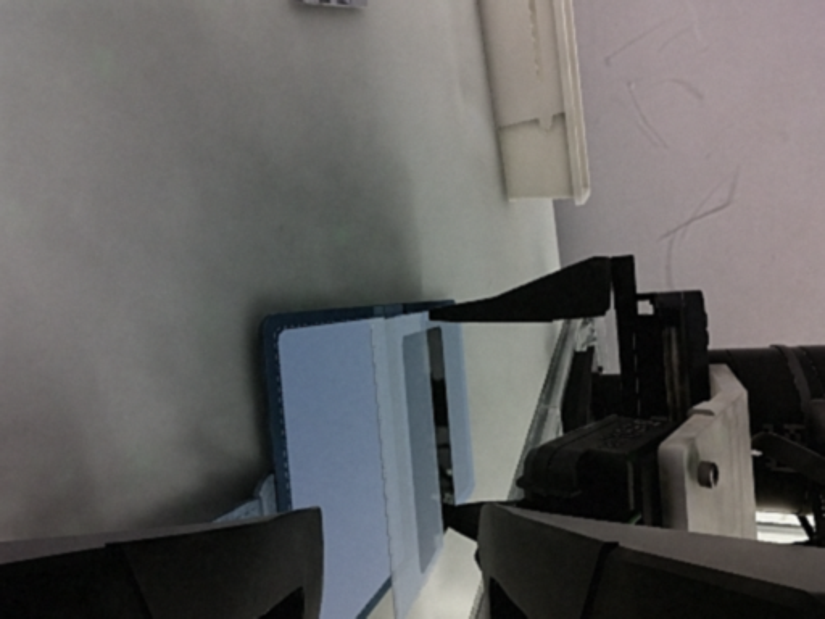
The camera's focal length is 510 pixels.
Relative to the gripper's current aim, how far over and up or down is the white rectangular bin at (519, 58)? No need to be exact. Tell me briefly. 3 inches to the right and 9 inches up.
Determine the axial distance between the fingertips and the white rectangular bin at (519, 58). No need to be exact. Tell me briefly. Approx. 12 inches.
To get the tool pointing straight at the point at (622, 498), which way do I go and by how much? No need to be exact. Answer in a sentence. The move is 2 inches to the right and 0 inches up.
State whether the point at (766, 465) appears left or right of the gripper. Answer in a sentence. That's right.
